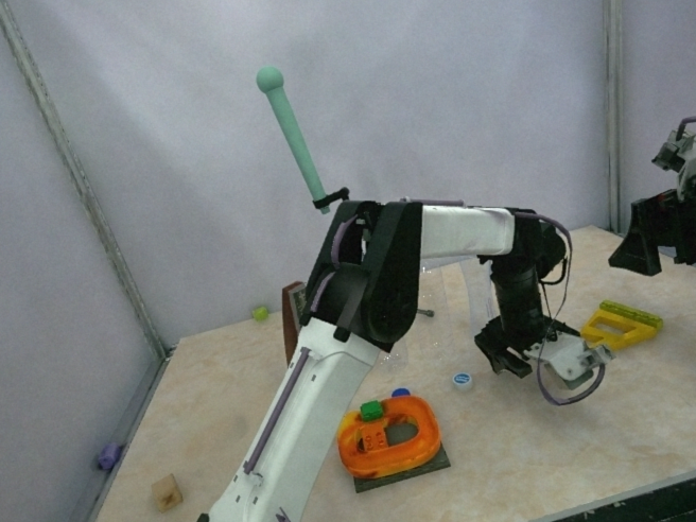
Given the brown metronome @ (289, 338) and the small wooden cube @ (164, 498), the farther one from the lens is the brown metronome.
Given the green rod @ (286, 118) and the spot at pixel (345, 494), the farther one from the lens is the green rod @ (286, 118).
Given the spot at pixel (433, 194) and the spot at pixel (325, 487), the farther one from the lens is the spot at pixel (433, 194).
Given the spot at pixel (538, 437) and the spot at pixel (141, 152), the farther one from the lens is the spot at pixel (141, 152).
